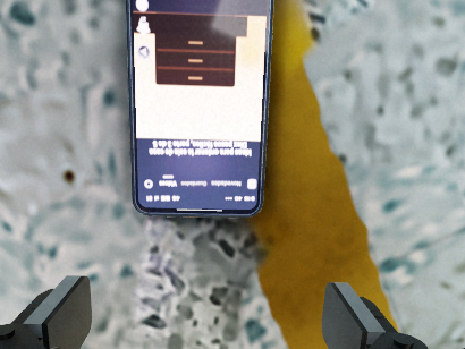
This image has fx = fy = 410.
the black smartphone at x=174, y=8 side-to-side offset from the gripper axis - 18 mm to the left
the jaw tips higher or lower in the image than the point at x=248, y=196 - lower
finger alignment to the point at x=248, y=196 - 22 mm to the right / 20 mm up
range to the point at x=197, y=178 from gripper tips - 95 mm
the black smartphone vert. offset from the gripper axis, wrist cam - 118 mm up
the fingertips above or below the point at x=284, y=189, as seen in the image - below
